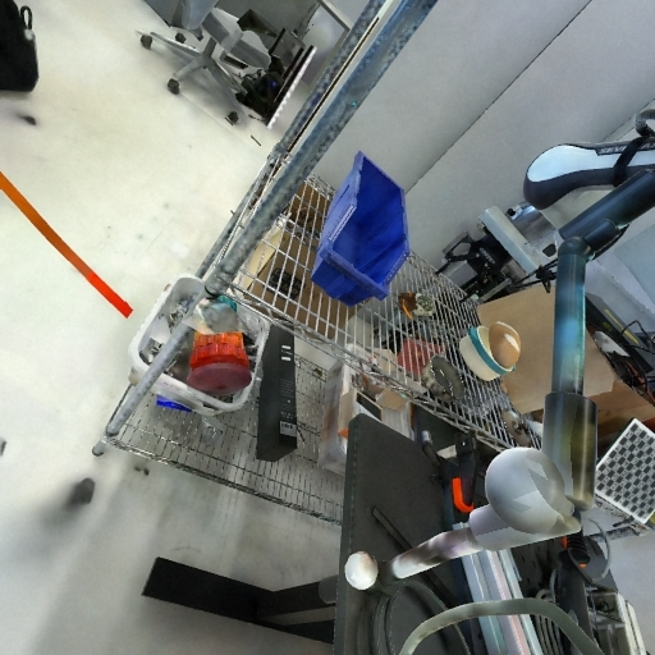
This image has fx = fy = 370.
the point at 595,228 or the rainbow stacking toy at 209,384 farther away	The rainbow stacking toy at 209,384.
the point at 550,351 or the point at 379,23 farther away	The point at 379,23.
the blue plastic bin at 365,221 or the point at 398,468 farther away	The blue plastic bin at 365,221.
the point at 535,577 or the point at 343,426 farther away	The point at 343,426.
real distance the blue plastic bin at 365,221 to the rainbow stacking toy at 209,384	21 in.
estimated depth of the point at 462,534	10 in.
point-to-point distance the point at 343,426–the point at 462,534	32 in.
